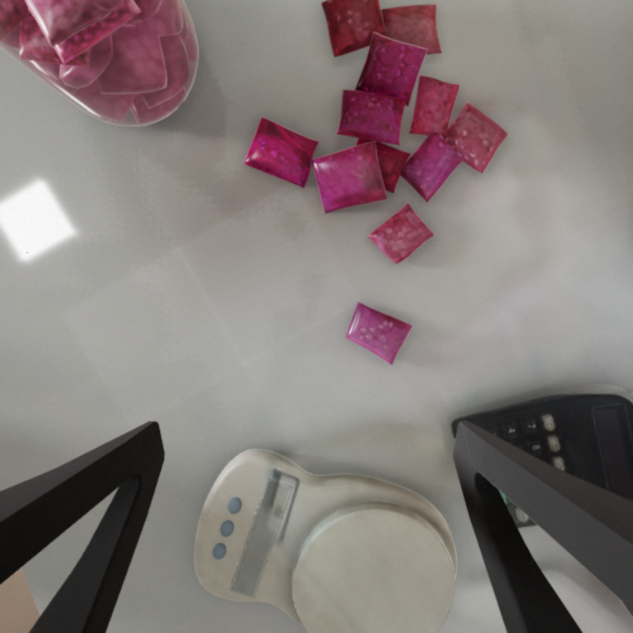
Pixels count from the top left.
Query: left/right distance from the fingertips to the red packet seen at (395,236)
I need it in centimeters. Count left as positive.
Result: -6.9
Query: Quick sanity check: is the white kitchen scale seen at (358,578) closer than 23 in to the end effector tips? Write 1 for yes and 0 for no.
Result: 1
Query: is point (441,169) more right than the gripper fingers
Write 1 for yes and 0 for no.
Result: 1
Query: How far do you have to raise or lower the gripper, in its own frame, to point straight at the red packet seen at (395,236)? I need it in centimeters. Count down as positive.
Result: -1.9
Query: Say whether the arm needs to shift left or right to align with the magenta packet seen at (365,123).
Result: right
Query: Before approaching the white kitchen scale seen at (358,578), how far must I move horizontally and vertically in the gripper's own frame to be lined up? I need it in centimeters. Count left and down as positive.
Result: -3.8, 24.5
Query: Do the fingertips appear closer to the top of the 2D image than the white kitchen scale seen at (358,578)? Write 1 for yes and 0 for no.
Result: 1
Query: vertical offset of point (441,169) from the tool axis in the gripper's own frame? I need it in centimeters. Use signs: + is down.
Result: -7.2
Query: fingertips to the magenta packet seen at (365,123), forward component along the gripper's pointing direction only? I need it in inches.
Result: 9.7
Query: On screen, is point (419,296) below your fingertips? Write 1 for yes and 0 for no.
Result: 0
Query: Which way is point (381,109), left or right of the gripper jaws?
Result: right
